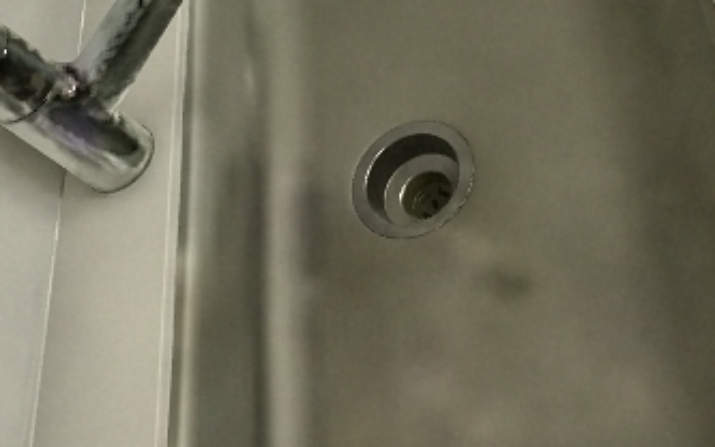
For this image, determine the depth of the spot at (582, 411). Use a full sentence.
The spot at (582, 411) is at a depth of 69.6 cm.
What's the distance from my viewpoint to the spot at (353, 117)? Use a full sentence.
From the lens, the spot at (353, 117) is about 89.7 cm away.
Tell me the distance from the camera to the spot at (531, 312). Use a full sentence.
The depth of the spot at (531, 312) is 74.5 cm.
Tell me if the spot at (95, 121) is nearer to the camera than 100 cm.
Yes
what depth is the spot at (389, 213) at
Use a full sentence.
The camera sees the spot at (389, 213) at a depth of 88.5 cm.
